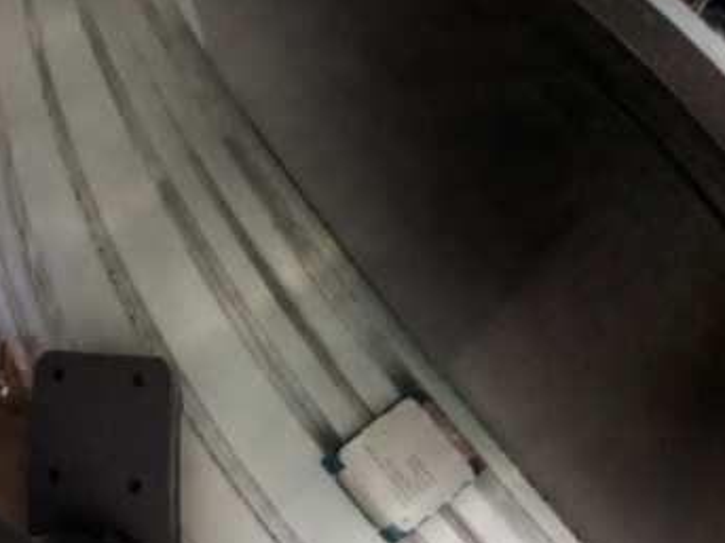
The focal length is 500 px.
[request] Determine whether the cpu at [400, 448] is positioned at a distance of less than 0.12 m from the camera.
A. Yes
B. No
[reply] B. No
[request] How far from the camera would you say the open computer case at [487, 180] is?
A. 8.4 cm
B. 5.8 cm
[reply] A. 8.4 cm
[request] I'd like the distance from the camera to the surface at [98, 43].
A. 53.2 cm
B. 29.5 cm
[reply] B. 29.5 cm
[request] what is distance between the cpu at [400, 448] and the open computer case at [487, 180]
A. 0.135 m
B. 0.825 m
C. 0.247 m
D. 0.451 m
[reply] A. 0.135 m
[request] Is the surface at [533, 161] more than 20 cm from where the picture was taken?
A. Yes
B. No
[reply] B. No
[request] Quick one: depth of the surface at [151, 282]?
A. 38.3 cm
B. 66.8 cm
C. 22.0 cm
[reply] C. 22.0 cm
